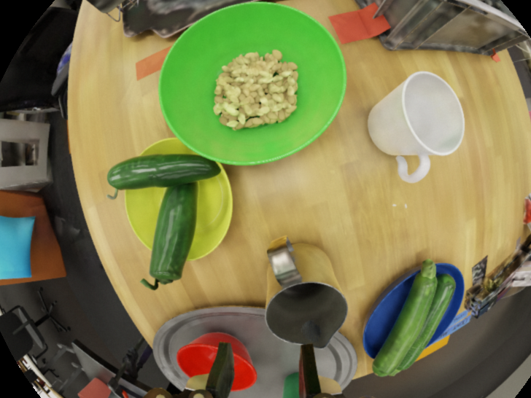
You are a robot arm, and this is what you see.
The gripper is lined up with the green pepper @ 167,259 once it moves 87 millimeters left and 38 millimeters up.
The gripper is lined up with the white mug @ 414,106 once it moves 157 millimeters right and 189 millimeters up.
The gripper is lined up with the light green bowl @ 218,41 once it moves 54 millimeters left and 247 millimeters up.
